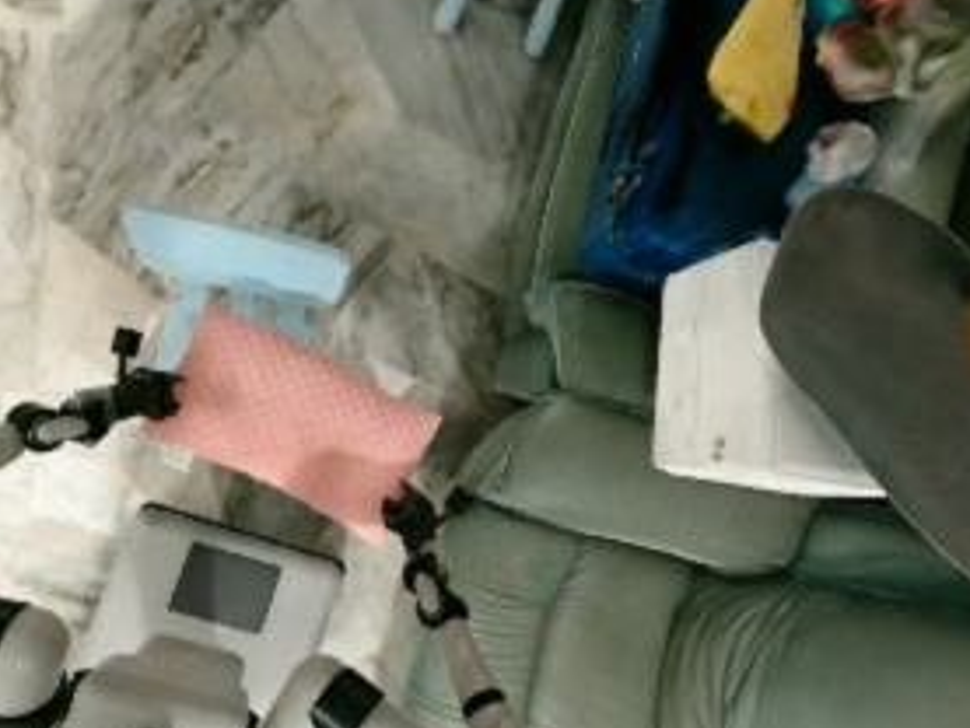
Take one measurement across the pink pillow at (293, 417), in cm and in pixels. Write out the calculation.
True span: about 22.2 cm
Endpoints: (266, 479), (321, 356)
Span in pixels = sqrt((321 - 266)^2 + (479 - 356)^2) = 135 px
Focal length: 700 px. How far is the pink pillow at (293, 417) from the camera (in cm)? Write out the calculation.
Depth = focal length * true span / span in pixels = 700 * 22.2 / 135 = 115.1 cm
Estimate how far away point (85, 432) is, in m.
0.98
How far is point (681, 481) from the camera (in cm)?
133.3
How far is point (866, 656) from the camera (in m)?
1.17
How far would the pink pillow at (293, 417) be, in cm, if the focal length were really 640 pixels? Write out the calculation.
Depth = focal length * true span / span in pixels = 640 * 22.2 / 135 = 105.2 cm
